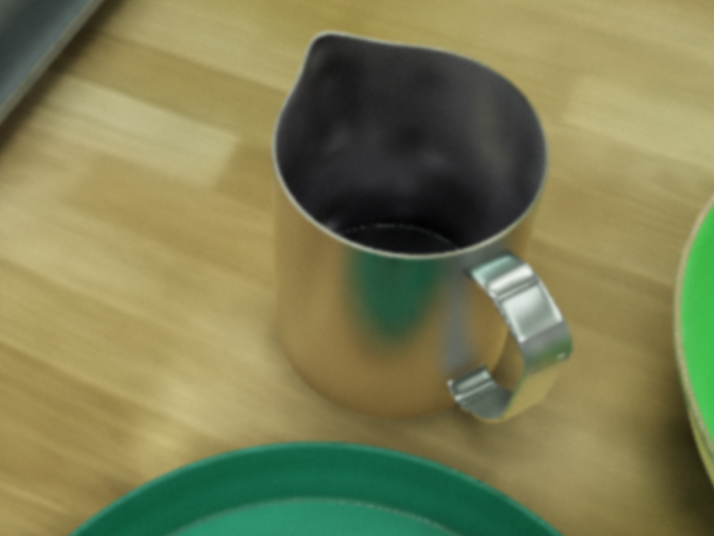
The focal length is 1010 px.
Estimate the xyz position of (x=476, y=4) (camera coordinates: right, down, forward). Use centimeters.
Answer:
(4.8, -10.5, 40.6)

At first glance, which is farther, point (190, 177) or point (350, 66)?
point (190, 177)

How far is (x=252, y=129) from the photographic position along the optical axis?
14.47 inches

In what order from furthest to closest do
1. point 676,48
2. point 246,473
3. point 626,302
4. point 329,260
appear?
point 676,48, point 626,302, point 246,473, point 329,260

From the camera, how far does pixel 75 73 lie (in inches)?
14.98

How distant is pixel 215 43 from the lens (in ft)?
1.284

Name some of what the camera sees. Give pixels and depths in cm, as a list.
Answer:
- metal cup [427,187]: 32.4 cm

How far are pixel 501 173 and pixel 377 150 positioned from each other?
4.0 cm

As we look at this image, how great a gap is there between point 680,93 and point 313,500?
0.209 m

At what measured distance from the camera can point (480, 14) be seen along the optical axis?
15.89 inches

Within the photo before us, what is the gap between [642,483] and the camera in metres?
0.298

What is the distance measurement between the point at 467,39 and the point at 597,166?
75 mm

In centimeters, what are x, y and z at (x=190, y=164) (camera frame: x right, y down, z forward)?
(-5.9, -3.7, 35.8)

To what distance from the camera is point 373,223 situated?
344 millimetres

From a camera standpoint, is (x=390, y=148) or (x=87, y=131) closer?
(x=390, y=148)

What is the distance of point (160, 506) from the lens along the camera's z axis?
276 millimetres

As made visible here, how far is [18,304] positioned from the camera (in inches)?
12.75
